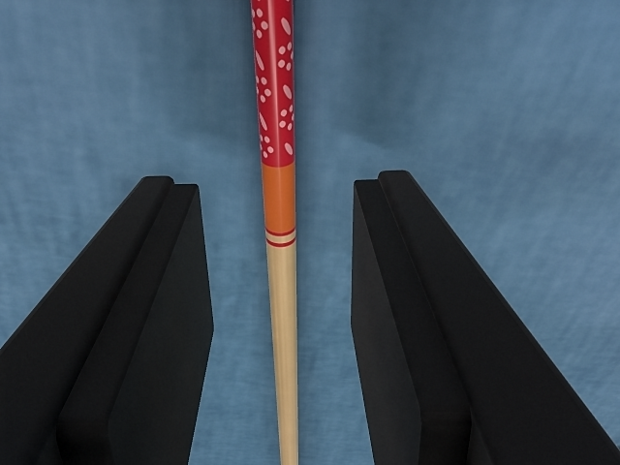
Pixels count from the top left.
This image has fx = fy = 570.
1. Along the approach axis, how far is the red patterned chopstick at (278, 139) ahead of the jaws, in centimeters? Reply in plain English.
To be level with the red patterned chopstick at (278, 139), the gripper must still advance 2.2 centimeters.
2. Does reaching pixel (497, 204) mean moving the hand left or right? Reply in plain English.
Compared with the jaws, pixel (497, 204) is off to the right.
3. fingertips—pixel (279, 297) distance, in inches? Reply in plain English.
Straight-line range from the fingertips to pixel (279, 297): 1.6 inches.
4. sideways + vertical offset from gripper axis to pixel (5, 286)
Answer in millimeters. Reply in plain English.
Aligning the claw with pixel (5, 286) in gripper coordinates takes 58 millimeters left and 26 millimeters down.
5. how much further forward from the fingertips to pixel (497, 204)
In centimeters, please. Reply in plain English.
The forward distance from the fingertips along the approach axis to pixel (497, 204) is 3.1 centimeters.
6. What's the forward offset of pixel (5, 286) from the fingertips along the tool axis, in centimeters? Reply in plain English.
The forward offset of pixel (5, 286) from the gripper's fingertips along the approach axis is 3.6 centimeters.
